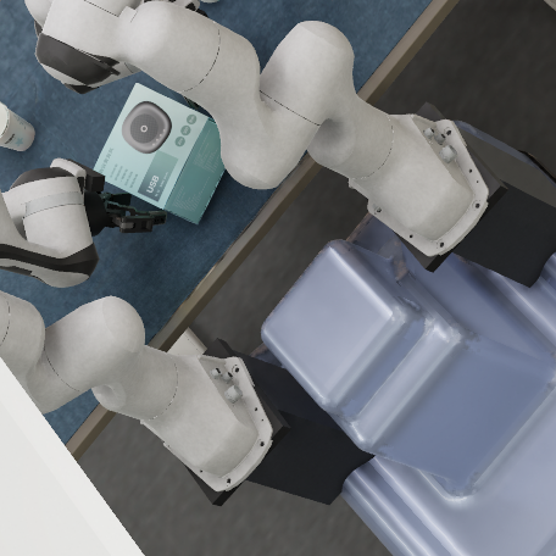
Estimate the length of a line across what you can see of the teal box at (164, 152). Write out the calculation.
True size ≈ 19.7 cm
Endpoints: (113, 127), (220, 180)
Apparent size = sqrt((220 - 113)^2 + (180 - 127)^2) = 119 px
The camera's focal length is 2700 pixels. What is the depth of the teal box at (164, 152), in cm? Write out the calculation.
Depth = focal length * true size / apparent size = 2700 * 19.7 / 119 = 447.0 cm
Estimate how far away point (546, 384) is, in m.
4.27
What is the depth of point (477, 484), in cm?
432.5
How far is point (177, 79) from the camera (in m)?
3.67
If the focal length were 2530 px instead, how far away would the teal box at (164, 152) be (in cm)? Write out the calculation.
Depth = focal length * true size / apparent size = 2530 * 19.7 / 119 = 418.8 cm
